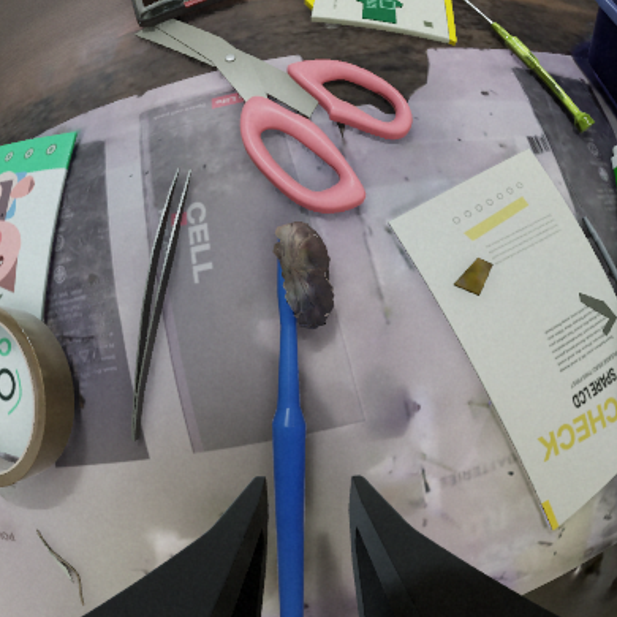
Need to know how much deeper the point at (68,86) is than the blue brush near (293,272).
36 mm.

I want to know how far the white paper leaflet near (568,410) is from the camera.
170 mm.

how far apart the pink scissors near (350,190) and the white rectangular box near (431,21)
147 mm.

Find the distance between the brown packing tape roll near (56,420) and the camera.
148 mm.

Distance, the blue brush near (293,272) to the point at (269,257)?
27 mm.

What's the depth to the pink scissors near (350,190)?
176 mm.

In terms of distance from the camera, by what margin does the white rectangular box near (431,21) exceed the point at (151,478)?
32 mm.

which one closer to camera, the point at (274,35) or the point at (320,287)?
The point at (320,287).

